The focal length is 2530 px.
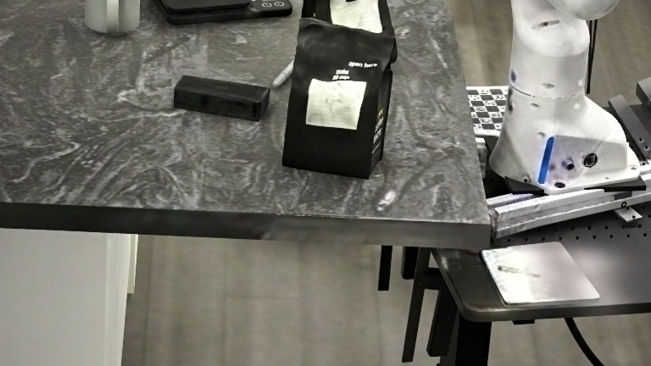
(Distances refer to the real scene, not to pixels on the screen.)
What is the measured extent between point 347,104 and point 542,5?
492 mm

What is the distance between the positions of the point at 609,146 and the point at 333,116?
0.596 meters

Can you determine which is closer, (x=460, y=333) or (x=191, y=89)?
(x=191, y=89)

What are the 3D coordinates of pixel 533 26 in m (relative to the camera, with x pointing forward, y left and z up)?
(3.650, -0.300, 0.226)

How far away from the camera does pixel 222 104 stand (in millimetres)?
3462

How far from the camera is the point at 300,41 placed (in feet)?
10.762

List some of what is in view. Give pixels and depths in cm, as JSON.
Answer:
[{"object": "black rectangular block", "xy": [231, 101], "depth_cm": 345.7}, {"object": "black packet", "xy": [328, 71], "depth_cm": 329.3}]

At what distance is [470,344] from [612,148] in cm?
38.0

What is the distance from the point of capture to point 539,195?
146.34 inches

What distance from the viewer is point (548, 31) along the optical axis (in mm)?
3643

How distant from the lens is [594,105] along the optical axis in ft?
12.296

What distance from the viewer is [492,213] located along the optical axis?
3.675 metres

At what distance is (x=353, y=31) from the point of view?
10.714ft

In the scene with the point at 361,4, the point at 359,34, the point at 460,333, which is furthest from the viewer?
the point at 460,333

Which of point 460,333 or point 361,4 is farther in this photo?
point 460,333

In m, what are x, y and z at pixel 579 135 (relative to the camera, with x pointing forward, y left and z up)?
(3.702, -0.371, 0.070)

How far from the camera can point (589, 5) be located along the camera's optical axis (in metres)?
3.526

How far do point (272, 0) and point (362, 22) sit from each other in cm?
27.7
